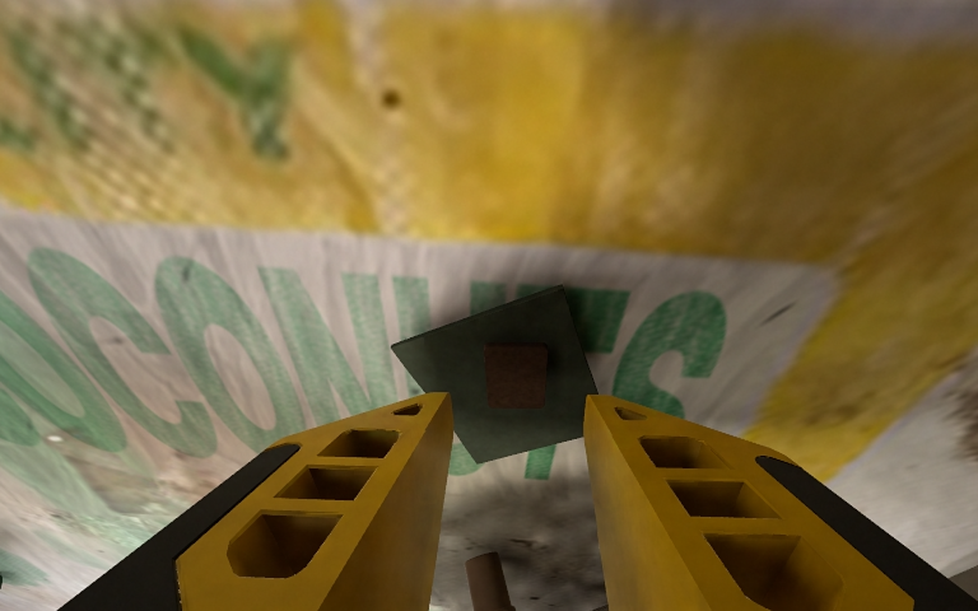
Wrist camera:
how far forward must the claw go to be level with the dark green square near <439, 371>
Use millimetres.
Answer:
13
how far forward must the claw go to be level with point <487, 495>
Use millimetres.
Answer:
24
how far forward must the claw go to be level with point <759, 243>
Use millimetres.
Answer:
12
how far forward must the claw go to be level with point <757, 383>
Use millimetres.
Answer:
18
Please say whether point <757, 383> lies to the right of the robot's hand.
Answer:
yes
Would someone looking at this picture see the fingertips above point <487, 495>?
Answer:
yes
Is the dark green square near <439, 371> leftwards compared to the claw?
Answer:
yes
